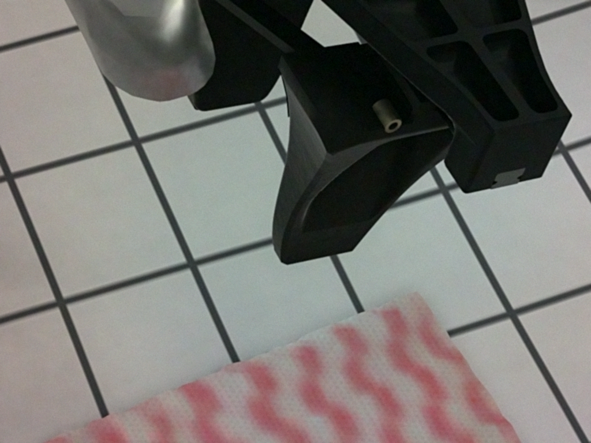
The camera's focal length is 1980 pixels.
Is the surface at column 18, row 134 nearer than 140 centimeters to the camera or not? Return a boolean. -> true
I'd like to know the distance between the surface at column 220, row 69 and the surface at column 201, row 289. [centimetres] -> 8.7 centimeters
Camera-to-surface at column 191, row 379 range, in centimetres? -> 54.2 centimeters
